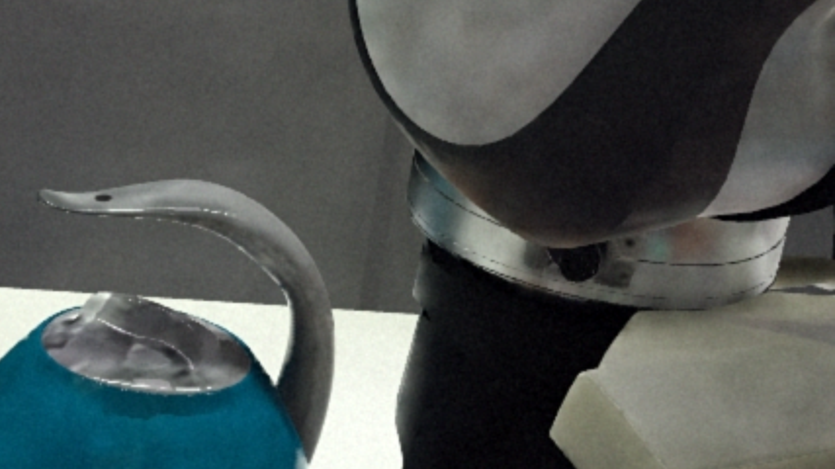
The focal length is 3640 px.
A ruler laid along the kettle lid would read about 65 millimetres.
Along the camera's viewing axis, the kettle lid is 1129 millimetres out.
